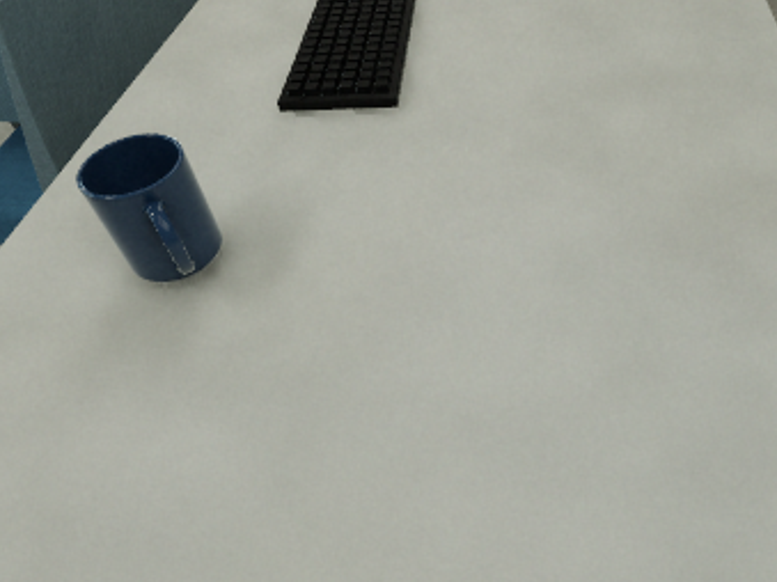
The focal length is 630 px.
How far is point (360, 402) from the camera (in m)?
0.439
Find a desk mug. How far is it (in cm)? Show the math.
Position in the image: (150, 200)
Endpoints: (117, 140), (186, 279)
Size in the image = √((186 − 117)² + (279 − 140)²) = 155 px
Actual size ≈ 12.5 cm
Distance from the camera = focal length × actual size ÷ size in the image = 630 × 12.5 ÷ 155 = 50.8 cm
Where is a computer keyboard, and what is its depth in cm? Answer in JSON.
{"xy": [367, 63], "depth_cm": 70.0}
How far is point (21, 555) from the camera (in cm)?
38.6
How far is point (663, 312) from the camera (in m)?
0.470
